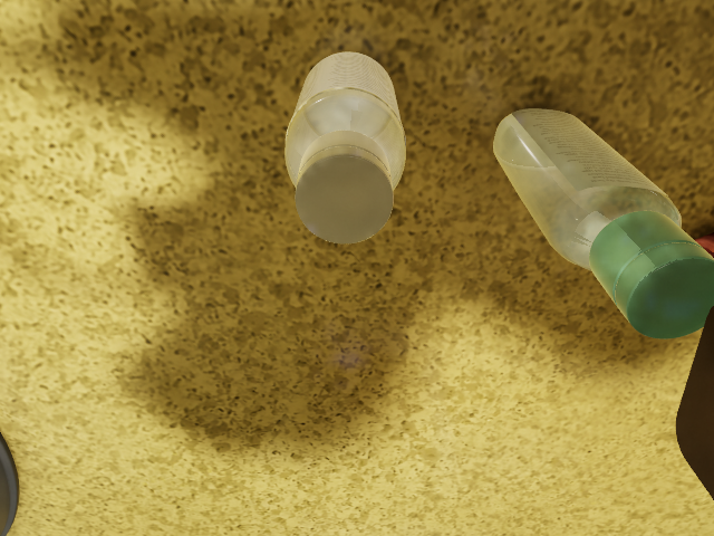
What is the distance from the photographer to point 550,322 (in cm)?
27.4

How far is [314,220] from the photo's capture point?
137 millimetres

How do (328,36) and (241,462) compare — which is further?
(241,462)

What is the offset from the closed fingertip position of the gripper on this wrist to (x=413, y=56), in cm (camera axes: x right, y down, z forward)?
(2.4, -8.5, 13.0)

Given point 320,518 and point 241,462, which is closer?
point 241,462

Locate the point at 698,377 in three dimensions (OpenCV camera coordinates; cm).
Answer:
(4.1, 1.3, 6.7)

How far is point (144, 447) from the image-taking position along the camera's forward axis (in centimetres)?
31.8

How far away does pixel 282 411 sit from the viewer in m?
0.304

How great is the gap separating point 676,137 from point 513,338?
114 mm

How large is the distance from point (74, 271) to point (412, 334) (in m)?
0.161

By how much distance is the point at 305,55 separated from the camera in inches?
8.24

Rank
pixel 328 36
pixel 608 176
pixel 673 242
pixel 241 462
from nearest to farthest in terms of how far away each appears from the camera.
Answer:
1. pixel 673 242
2. pixel 608 176
3. pixel 328 36
4. pixel 241 462

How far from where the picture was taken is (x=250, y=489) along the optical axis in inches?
13.30

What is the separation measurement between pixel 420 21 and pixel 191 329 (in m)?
0.174

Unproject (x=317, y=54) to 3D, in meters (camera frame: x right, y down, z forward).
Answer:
(-0.015, -0.079, 0.209)

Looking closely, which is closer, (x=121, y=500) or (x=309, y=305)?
(x=309, y=305)

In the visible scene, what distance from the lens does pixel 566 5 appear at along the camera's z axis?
0.201m

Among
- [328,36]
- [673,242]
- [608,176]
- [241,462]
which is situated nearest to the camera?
[673,242]

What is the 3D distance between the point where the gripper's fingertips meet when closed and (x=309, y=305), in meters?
0.189

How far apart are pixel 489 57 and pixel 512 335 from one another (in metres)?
0.134

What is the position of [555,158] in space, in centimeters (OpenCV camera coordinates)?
(6.1, -3.4, 17.4)

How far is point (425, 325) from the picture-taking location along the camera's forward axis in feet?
0.902

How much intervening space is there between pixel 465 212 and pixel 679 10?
0.106m

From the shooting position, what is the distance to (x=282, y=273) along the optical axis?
25.9 cm

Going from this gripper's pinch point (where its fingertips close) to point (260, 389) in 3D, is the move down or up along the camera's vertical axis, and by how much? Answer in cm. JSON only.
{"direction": "down", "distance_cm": 5.7}

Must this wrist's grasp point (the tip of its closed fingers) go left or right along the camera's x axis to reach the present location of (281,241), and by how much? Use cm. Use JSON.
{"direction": "left", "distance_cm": 3.1}

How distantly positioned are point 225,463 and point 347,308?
13.1 centimetres
